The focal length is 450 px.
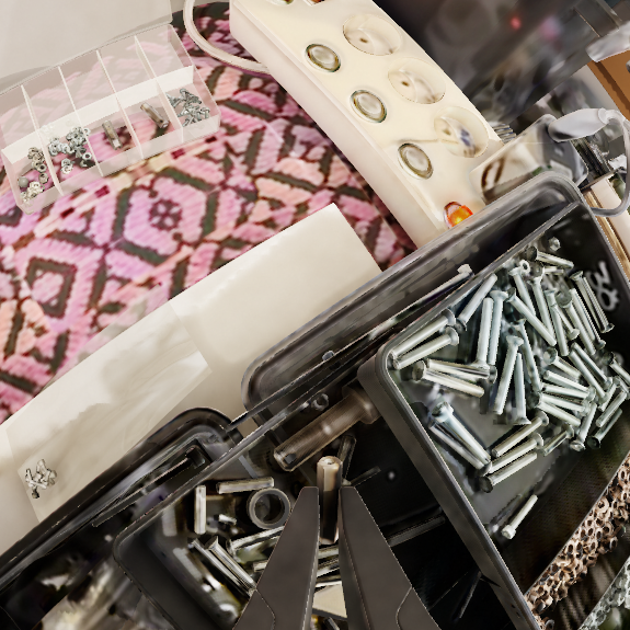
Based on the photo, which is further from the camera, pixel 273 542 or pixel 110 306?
pixel 110 306

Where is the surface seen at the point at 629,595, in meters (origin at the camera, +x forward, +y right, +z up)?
(0.149, 0.160, -0.129)

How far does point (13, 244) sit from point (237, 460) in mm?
193

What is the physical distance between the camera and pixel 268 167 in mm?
277

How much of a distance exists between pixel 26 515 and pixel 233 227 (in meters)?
0.211

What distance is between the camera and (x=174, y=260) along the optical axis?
252 mm

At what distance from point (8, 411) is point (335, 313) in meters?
0.197

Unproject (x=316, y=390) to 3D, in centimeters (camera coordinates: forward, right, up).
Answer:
(15.7, 0.0, -2.7)

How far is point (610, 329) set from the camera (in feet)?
0.612

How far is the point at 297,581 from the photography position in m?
0.076

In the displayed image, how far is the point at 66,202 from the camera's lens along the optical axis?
23.7cm

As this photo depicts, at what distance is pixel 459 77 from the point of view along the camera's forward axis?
0.308 m

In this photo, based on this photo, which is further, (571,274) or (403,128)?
(403,128)

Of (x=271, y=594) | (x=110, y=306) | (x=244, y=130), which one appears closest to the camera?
(x=271, y=594)

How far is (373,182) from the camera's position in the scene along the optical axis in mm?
280

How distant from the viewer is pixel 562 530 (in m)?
0.141

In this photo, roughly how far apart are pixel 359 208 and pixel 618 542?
0.245 m
